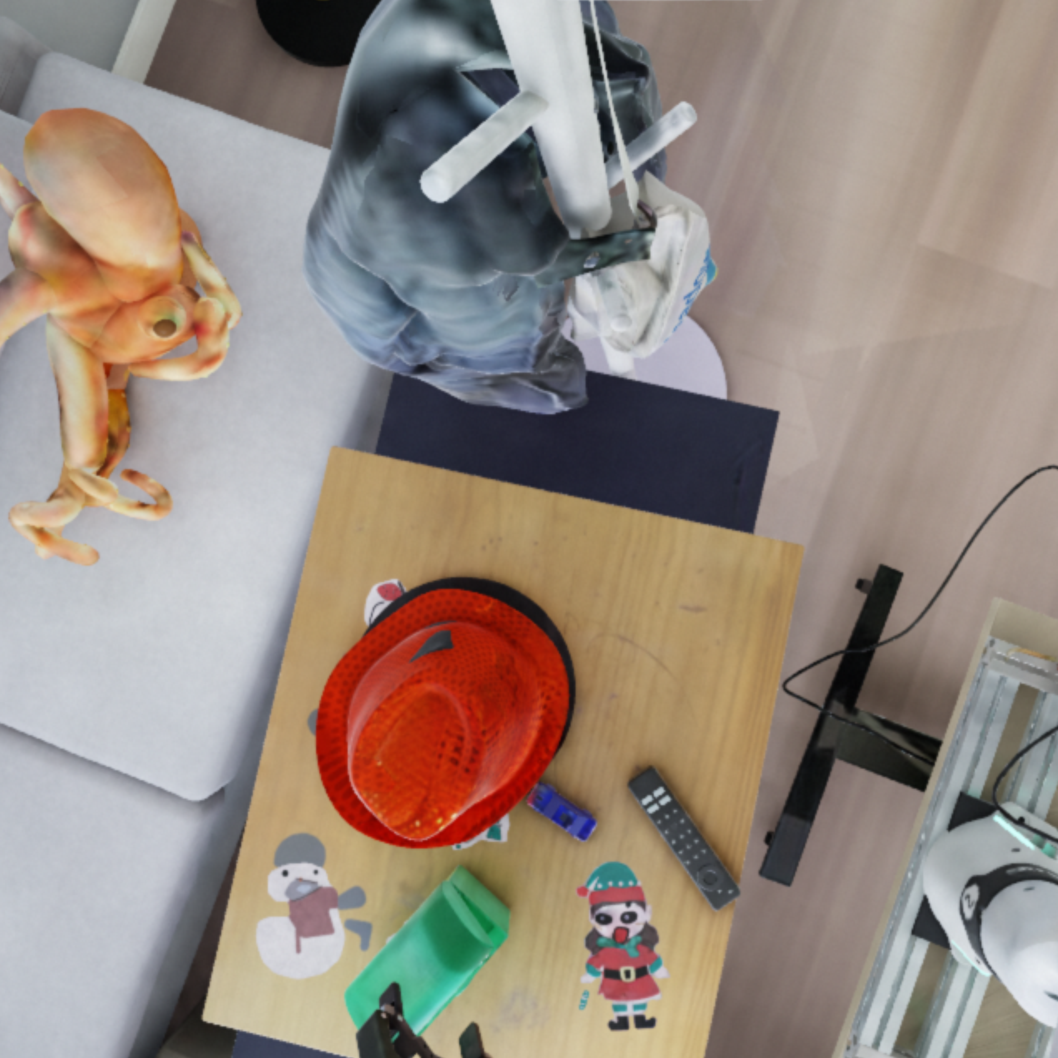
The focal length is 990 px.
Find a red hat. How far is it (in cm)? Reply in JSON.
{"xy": [451, 784], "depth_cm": 86.8}
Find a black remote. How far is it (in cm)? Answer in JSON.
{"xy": [654, 799], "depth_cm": 97.8}
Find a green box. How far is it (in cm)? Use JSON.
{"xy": [428, 957], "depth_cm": 89.4}
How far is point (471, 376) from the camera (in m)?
1.166
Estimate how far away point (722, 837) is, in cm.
98.7
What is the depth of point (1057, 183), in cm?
194.9
